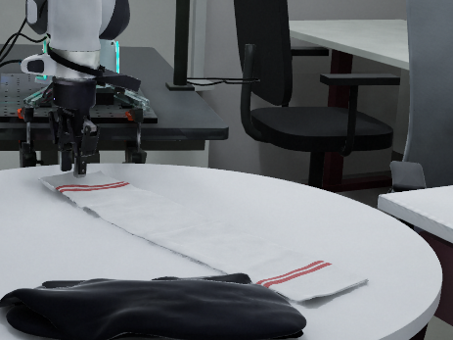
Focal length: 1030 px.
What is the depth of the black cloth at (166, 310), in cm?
124.6
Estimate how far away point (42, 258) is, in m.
1.47
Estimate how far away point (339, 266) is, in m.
1.51
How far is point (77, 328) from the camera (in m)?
1.19
